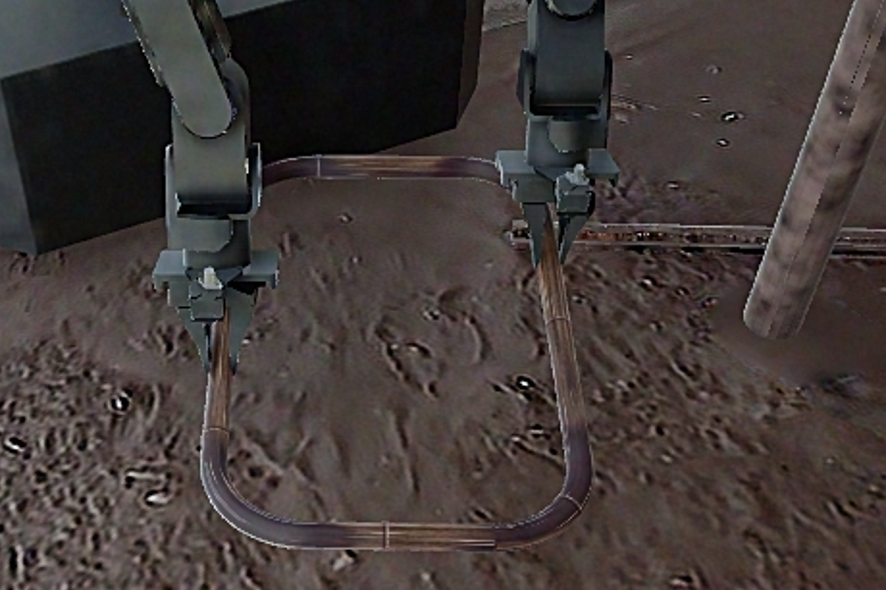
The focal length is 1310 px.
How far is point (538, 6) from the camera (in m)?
1.12
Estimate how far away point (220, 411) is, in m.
1.09
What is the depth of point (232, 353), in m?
1.12
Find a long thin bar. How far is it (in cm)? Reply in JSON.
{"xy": [690, 236], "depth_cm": 136.0}
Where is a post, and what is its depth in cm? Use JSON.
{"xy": [861, 114], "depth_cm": 108.1}
